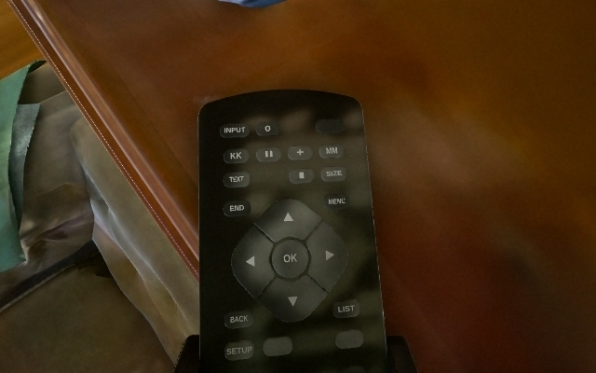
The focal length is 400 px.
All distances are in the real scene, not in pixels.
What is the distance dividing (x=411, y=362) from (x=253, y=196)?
0.213 feet

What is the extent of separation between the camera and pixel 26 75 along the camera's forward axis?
53.8 centimetres

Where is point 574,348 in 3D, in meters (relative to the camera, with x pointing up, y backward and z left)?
(-0.061, -0.151, -0.104)

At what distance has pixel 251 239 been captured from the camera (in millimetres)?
118

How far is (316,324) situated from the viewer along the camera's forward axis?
0.377ft

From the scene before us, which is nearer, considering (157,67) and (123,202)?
(157,67)

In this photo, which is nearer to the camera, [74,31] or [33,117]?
[74,31]

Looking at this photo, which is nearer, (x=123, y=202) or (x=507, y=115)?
(x=507, y=115)

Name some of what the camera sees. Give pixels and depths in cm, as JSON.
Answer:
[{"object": "black remote", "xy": [270, 202], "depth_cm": 12.2}]

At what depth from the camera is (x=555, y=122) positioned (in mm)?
169

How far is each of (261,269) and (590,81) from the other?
167mm

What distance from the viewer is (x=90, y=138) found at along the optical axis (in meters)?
0.486

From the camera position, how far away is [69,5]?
16.0cm

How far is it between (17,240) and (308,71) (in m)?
0.479

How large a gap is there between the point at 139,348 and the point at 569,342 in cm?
71.0

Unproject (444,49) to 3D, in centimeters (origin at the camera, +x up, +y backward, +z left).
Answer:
(5.8, -17.0, -6.2)

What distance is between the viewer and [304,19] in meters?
0.167

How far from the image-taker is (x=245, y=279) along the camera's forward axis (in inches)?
4.55
